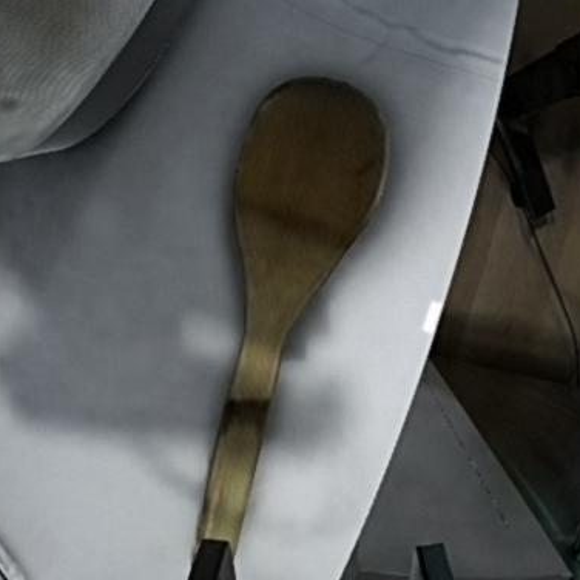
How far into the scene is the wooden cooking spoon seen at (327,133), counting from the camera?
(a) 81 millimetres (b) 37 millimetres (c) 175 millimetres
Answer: (c)
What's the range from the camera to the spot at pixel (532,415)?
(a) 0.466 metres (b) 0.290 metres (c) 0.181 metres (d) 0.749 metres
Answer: (d)
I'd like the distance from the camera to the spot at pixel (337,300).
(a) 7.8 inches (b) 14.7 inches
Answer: (a)
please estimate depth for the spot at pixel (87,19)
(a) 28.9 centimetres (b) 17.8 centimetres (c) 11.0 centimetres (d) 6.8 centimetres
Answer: (c)
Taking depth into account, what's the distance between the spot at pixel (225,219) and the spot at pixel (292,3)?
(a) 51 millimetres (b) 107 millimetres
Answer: (b)
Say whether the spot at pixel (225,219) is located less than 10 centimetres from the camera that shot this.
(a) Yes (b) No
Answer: (b)
